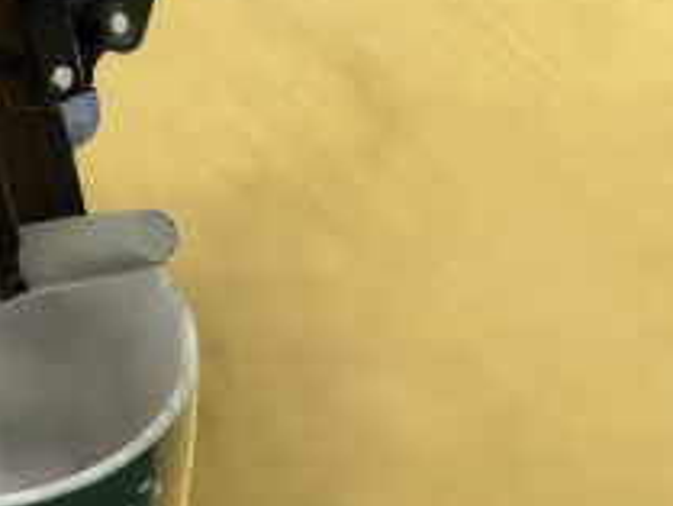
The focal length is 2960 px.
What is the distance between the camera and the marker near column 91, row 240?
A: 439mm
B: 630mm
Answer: B
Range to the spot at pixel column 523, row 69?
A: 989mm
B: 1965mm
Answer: A
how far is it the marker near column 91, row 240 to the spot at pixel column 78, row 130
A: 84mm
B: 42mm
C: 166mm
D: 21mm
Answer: B
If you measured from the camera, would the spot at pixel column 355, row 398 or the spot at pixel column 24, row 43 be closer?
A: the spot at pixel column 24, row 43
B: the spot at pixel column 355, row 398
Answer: A
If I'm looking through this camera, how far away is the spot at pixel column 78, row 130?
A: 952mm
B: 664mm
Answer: B
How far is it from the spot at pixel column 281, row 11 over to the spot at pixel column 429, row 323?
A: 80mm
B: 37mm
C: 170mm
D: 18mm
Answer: C
